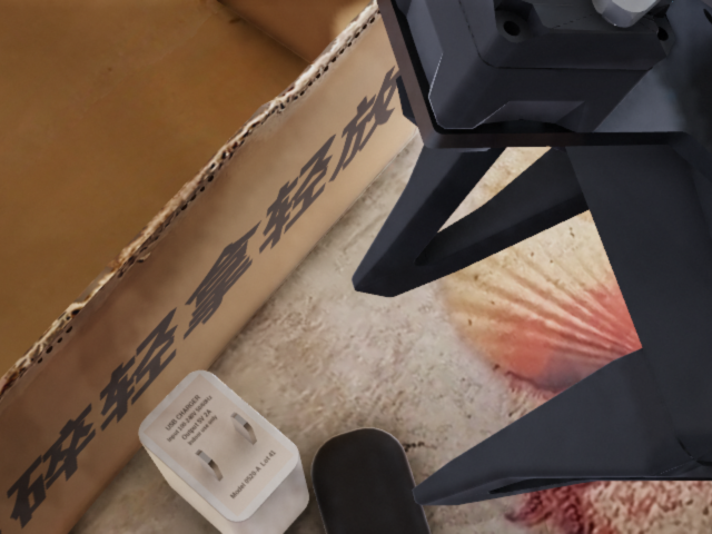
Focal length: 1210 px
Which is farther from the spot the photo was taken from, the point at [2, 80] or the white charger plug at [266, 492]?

The point at [2, 80]

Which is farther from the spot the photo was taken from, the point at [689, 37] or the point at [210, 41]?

The point at [210, 41]

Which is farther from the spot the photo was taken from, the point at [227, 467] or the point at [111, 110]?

The point at [111, 110]

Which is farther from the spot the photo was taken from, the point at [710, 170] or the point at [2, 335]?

The point at [2, 335]

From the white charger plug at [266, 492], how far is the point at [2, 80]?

7 in

